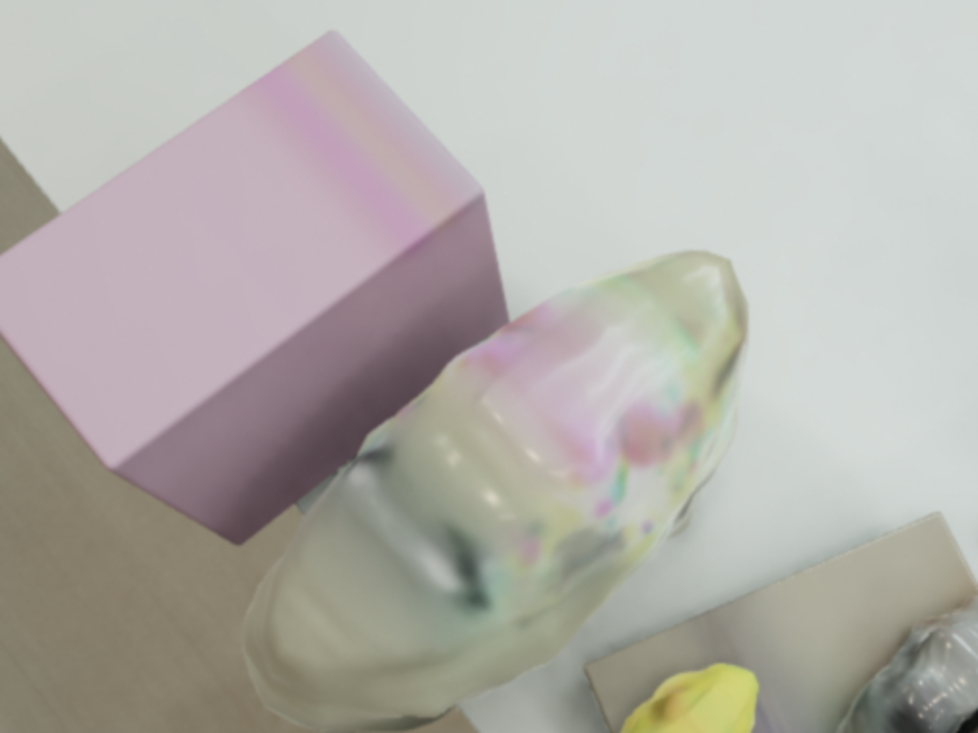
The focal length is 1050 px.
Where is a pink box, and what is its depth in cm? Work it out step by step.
Location: (330, 194)
Edges: (77, 432), (443, 145)
Apparent span = sqrt((443 - 77)^2 + (432 - 145)^2) = 465 px
Actual span: about 18.8 cm
Distance from the camera = focal length * actual span / apparent span = 1050 * 18.8 / 465 = 42.5 cm
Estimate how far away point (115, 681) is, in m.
1.264
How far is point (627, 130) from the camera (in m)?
0.632
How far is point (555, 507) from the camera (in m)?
0.420
